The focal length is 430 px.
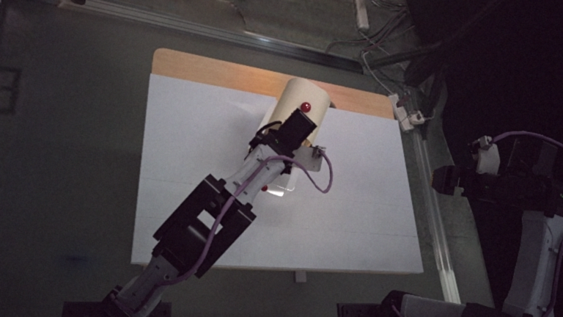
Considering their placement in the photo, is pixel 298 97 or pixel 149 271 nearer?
pixel 149 271

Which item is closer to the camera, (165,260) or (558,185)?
(165,260)

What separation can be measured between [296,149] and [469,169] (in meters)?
0.36

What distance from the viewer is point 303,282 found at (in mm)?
1725

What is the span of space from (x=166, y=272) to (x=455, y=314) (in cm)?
54.9

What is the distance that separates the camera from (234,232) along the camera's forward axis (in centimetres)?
59.1

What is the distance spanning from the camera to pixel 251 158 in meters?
0.71

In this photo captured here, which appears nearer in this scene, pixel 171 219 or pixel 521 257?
pixel 171 219

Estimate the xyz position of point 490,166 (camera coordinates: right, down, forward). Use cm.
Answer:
(43.2, 1.6, 88.8)

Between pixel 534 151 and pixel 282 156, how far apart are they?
1.522ft

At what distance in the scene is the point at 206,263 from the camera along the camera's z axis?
1.950 ft

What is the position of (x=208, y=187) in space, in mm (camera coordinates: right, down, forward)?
(-100, 40, 591)

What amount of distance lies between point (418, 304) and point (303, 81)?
0.57m

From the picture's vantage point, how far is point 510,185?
801 mm

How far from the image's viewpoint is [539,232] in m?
0.71

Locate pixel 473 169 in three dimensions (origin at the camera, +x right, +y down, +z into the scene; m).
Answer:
(0.395, 0.023, 0.882)

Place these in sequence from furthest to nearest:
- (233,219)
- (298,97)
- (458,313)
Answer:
1. (298,97)
2. (458,313)
3. (233,219)

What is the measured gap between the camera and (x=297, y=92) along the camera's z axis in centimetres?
103.2

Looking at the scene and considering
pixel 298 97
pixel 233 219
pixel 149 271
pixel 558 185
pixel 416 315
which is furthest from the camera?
pixel 298 97

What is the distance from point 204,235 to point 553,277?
56.1cm

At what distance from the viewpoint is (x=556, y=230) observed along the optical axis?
27.90 inches

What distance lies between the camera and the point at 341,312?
1064 millimetres

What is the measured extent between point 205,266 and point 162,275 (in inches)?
3.75
